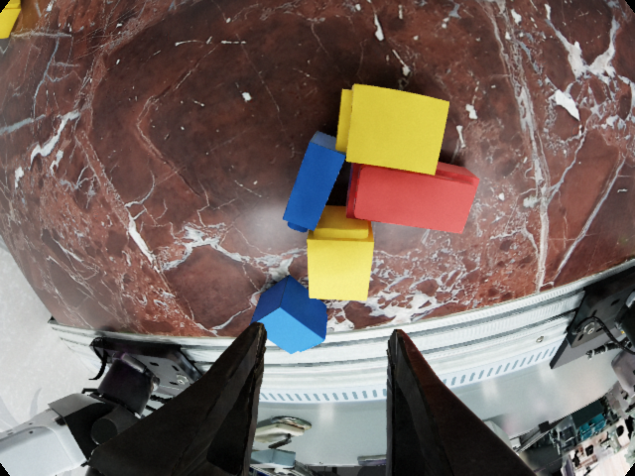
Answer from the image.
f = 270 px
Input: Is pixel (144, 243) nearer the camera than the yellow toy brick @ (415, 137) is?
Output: no
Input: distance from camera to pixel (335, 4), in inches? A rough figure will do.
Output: Maybe 4 in.
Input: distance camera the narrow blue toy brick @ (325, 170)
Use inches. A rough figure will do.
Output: It's roughly 4 in from the lens.
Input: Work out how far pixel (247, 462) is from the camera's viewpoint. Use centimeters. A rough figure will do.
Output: The camera is 7 cm from pixel (247, 462).
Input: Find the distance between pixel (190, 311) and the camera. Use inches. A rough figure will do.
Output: Maybe 8 in.
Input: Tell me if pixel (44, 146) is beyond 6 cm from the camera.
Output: yes
